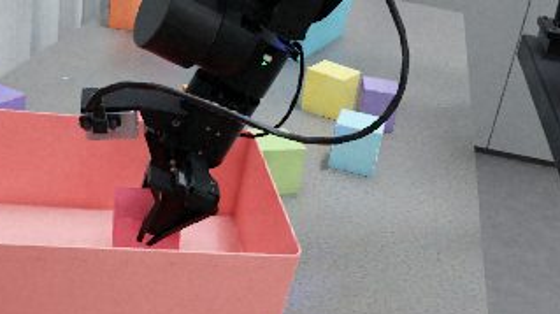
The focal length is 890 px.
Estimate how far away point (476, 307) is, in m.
0.86
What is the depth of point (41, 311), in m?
0.66
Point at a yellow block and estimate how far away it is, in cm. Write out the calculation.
Pixel: (322, 86)
Edges: (323, 117), (336, 63)
Size in the image = √((336 − 323)² + (117 − 63)²) = 56 px
Physical size ≈ 7.9 cm
Distance from the camera = focal length × physical size ÷ size in the image = 890 × 7.9 ÷ 56 = 125.6 cm
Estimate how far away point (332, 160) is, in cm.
107.8
